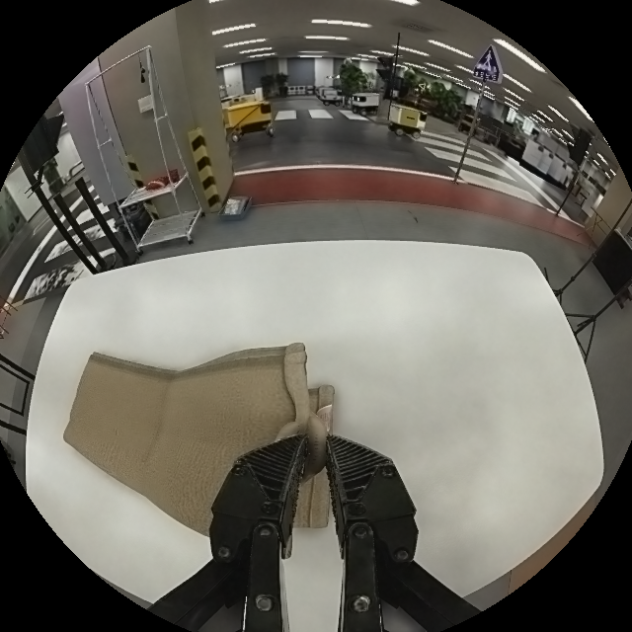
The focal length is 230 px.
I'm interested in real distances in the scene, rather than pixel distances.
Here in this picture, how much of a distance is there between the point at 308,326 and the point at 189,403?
0.569ft

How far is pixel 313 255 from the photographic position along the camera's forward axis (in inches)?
14.66

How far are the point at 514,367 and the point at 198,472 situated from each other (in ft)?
1.385

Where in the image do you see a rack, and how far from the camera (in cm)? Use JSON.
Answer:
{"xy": [179, 233], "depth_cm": 157.0}

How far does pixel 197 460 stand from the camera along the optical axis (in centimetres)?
14.9

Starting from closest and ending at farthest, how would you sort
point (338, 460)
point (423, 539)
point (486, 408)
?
point (338, 460)
point (423, 539)
point (486, 408)

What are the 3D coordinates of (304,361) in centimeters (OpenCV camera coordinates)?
(-0.8, 3.1, 15.8)

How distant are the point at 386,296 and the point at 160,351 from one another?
0.337 metres

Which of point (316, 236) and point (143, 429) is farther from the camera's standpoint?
point (316, 236)

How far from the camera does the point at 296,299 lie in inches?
12.82

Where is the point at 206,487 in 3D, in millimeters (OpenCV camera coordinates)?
(-79, 125, 125)

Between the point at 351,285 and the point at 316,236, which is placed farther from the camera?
the point at 316,236

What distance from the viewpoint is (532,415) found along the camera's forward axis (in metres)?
0.222

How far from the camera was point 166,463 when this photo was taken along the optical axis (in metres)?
0.160

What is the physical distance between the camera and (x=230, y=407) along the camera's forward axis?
16.6 centimetres

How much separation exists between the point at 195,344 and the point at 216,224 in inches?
70.08

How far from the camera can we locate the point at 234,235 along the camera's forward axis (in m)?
1.637

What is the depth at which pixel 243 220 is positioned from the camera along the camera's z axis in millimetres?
1741
